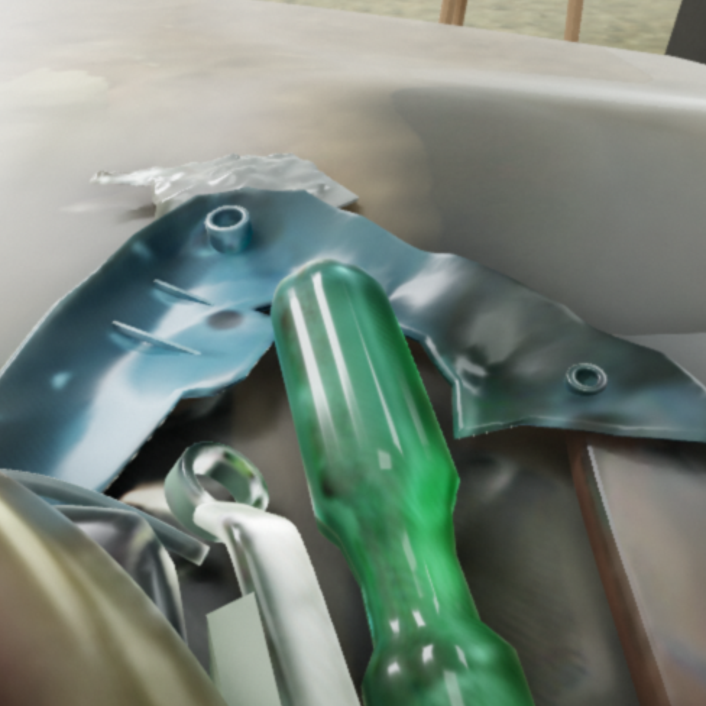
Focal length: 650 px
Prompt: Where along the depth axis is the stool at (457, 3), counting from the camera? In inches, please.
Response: 59.4 inches

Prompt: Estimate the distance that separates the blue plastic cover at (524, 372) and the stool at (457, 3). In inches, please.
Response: 62.5 inches

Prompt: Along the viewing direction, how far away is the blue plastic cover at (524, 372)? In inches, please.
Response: 5.8 inches

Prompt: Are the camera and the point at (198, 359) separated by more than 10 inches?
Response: nope

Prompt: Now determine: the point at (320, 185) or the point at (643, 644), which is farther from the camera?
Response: the point at (320, 185)

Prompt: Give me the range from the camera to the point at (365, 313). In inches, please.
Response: 5.2 inches

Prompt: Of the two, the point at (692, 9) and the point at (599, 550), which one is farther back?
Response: the point at (692, 9)

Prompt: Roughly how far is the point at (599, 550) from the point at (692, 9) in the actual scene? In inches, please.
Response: 20.8 inches

